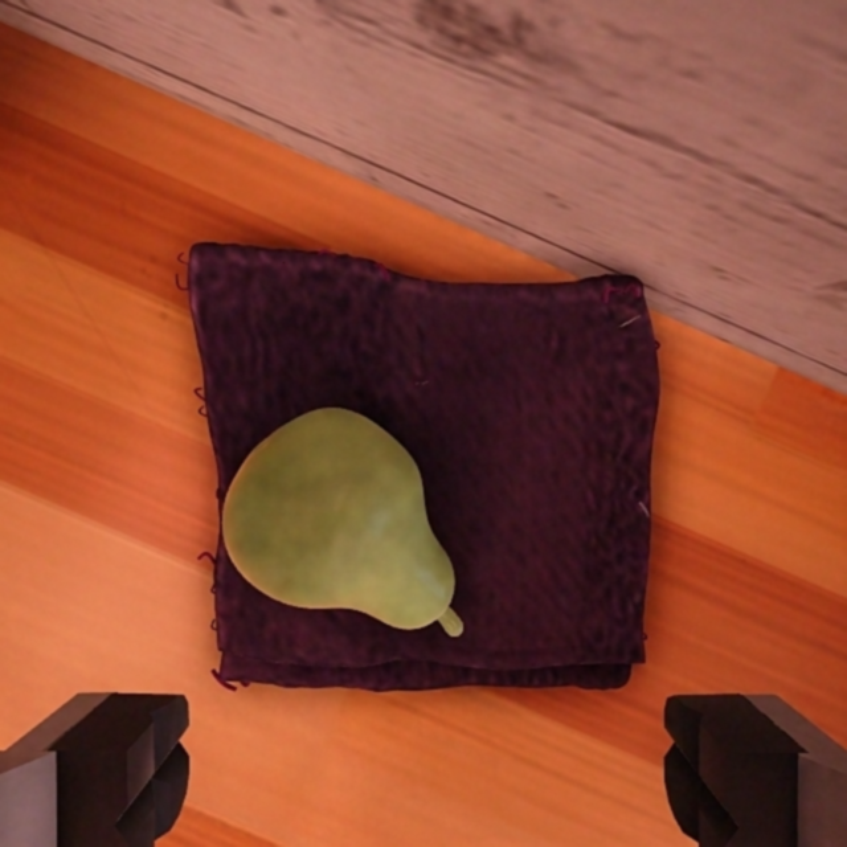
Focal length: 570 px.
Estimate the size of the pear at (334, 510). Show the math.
True span ≈ 4.0 cm
Edges: (229, 488), (432, 531)
Span in pixels = √((432 - 229)² + (531 - 488)²) = 208 px
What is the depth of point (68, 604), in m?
0.150
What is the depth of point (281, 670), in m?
0.139
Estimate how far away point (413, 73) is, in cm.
9.1
